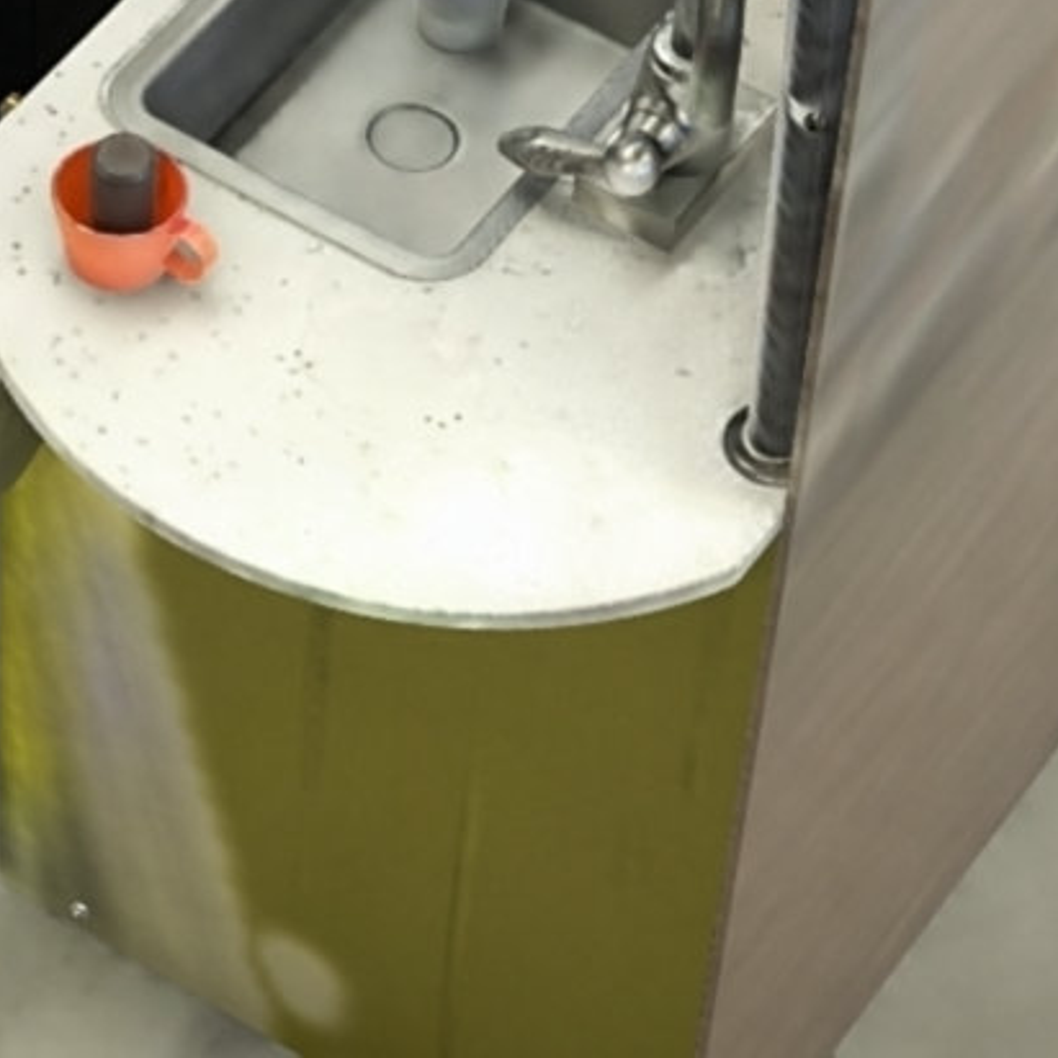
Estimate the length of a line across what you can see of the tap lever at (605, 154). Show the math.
Physical size ≈ 7.9 cm
Opposite edges: (499, 154), (682, 154)
Size in pixels = 682 − 499 = 183 px
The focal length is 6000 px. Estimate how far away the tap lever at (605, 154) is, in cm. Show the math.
Depth = focal length × physical size ÷ size in pixels = 6000 × 7.9 ÷ 183 = 259.0 cm
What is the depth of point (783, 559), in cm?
245.5
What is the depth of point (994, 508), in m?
2.724
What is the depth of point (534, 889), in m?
2.707
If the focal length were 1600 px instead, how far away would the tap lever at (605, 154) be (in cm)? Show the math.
Depth = focal length × physical size ÷ size in pixels = 1600 × 7.9 ÷ 183 = 69.1 cm
